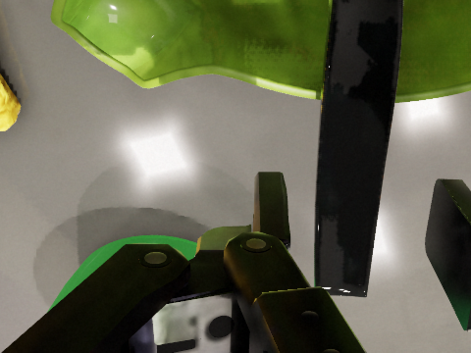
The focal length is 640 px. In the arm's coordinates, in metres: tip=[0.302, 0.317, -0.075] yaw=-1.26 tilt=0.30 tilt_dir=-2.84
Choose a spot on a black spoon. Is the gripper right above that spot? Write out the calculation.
Black spoon: at (366, 39)
Going straight down, the gripper lands at: (348, 170)
Gap right in the picture ~ 0.001 m
Gap up in the picture ~ 0.033 m
Picture right, in the arm's axes = (cos(yaw), sin(yaw)) = (cos(-1.26), sin(-1.26)) = (0.306, -0.952)
Picture up, in the arm's axes = (-sin(yaw), cos(yaw)) = (0.952, 0.306)
Move = gap right * picture right + gap up * picture up = 0.001 * (0.306, -0.952) + 0.033 * (0.952, 0.306) = (0.032, 0.009) m
Target = tip + move = (0.302, 0.317) + (0.032, 0.009) = (0.334, 0.326) m
Length of the move = sqrt(0.032**2 + 0.009**2) = 0.033 m
Lined up (within 0.02 m)? 0.033 >= 0.02, so no
